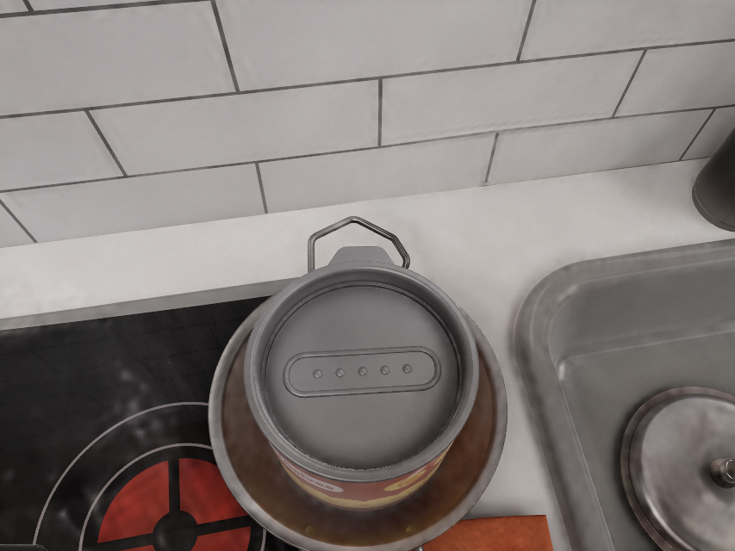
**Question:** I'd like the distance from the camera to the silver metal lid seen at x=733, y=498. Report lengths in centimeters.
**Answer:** ~26.6cm.

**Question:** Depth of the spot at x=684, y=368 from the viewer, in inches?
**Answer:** ~12.1in.

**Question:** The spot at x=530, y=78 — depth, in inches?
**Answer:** ~9.0in.

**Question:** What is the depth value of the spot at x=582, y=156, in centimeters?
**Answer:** ~27.6cm.

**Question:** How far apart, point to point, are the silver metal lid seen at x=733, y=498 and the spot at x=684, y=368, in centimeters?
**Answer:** ~6.7cm.

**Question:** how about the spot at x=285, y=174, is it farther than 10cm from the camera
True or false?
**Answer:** True.

